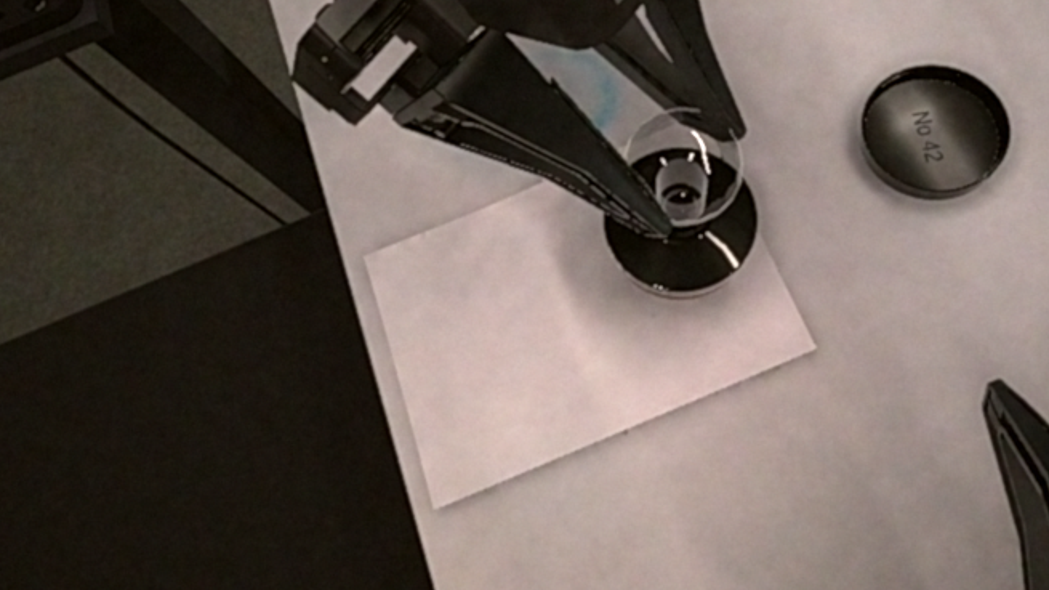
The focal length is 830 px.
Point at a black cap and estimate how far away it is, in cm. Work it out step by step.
Pixel: (920, 137)
Edge pixels: (882, 81), (983, 182)
Size in pixels = sqrt((983 - 882)^2 + (182 - 81)^2) = 143 px
Physical size ≈ 5.4 cm
Depth = focal length * physical size / size in pixels = 830 * 5.4 / 143 = 31.3 cm
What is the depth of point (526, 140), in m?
0.193
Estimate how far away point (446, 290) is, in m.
0.324
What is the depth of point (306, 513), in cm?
48.3
